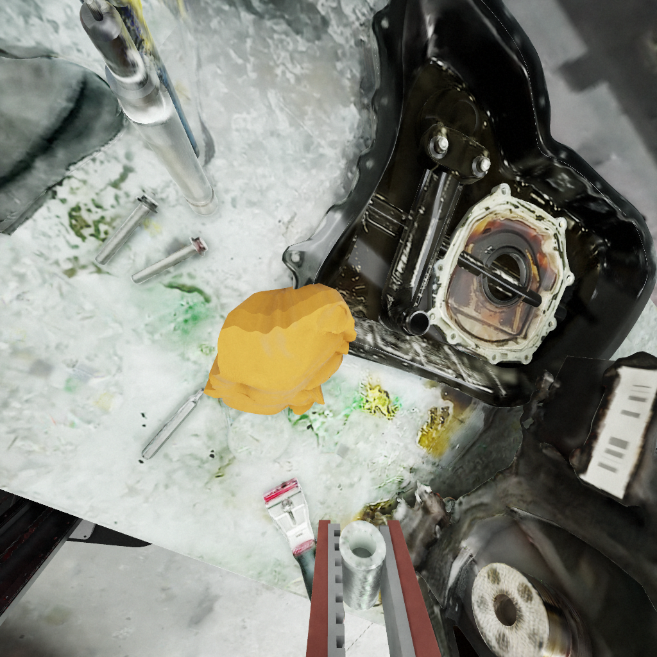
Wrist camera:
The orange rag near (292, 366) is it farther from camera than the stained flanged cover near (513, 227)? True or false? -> false
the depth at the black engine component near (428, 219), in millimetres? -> Its depth is about 243 millimetres.
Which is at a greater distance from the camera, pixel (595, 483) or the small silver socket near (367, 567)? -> Farther: pixel (595, 483)
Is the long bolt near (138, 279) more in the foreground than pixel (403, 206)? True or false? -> true
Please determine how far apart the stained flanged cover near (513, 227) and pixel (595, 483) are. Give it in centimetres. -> Somewhere around 24.7 centimetres.
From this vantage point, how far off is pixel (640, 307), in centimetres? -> Close to 31.8 centimetres.
